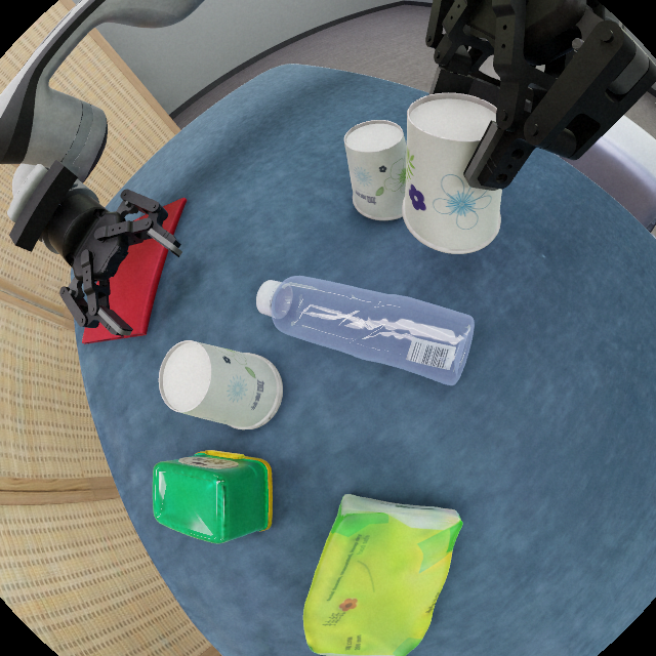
Question: Check whether the distance from the camera to the point at (145,285) is below 15 cm. Reply YES or NO.
Answer: NO

Question: Give the depth of the yellow green tissue pack near (408,554) relative to the camera.
Answer: 15.1 cm

Question: Quick one: the green box near (190,498) nearer the lens than the point at (296,113)? Reply YES or NO.
Answer: YES

Question: Tell which is farther away: the white paper cup near (217,386) or the point at (180,293).
Answer: the point at (180,293)

Question: What distance separates the translucent plastic bottle near (382,335) from the camera?
Answer: 19.8 cm

Question: Tell me the distance from the camera to the point at (566,279).
Answer: 21.4 cm

Question: From where this photo was taken, how far away is the point at (260,487)?
Answer: 22.2 cm

